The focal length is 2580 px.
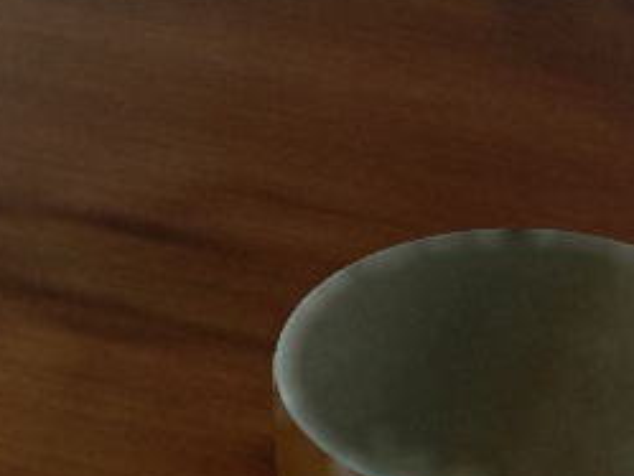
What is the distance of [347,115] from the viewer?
69.6 centimetres

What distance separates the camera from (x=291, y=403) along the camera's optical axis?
388 mm

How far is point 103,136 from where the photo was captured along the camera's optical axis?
0.689 meters

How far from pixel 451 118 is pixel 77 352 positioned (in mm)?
141

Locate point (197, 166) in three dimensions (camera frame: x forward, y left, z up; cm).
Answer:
(67.4, 3.1, 1.8)

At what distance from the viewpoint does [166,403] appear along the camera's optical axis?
1.921ft

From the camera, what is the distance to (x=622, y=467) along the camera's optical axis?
373mm

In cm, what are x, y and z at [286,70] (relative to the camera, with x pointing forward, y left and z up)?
(71.8, 0.8, 4.6)

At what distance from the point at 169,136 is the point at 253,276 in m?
0.073

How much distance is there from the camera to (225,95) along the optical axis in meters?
0.706

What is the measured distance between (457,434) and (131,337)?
23.7cm

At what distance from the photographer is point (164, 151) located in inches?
26.83

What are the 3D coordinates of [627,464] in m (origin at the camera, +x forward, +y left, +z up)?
(0.373, -0.045, -0.033)

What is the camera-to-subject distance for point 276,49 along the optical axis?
0.728m

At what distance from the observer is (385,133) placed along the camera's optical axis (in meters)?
0.687
